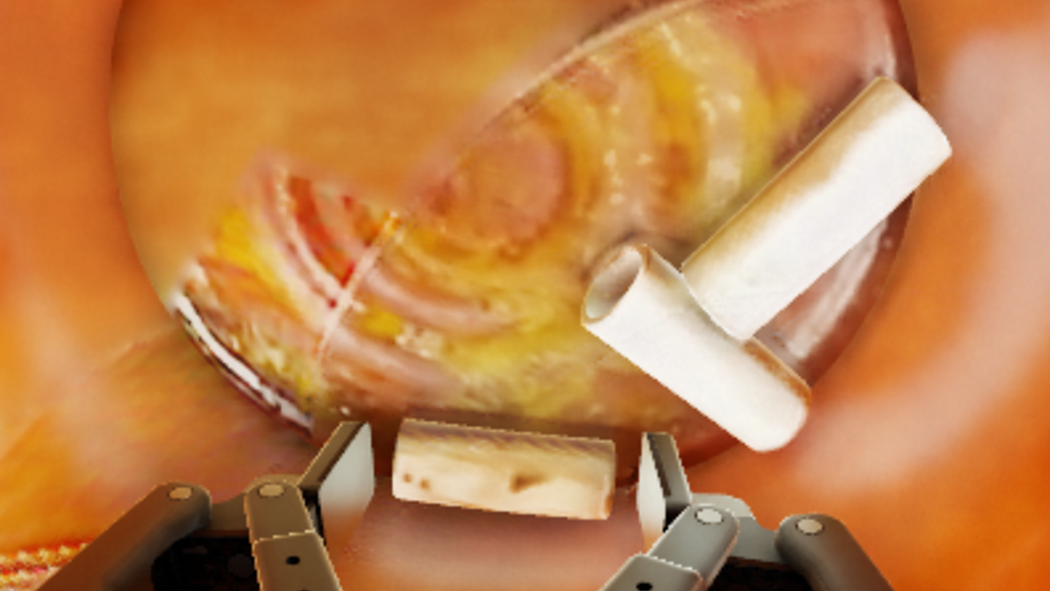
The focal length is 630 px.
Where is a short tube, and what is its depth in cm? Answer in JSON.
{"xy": [491, 465], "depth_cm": 15.7}
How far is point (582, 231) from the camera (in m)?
0.141
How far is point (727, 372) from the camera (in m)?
0.135
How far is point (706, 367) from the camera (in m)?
0.134
